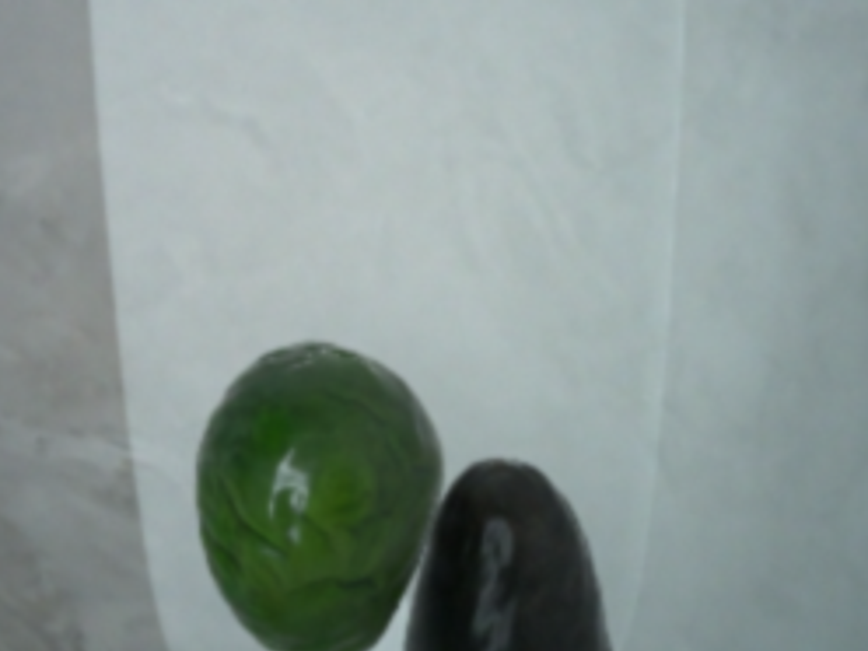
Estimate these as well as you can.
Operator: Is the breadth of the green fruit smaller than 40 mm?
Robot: No
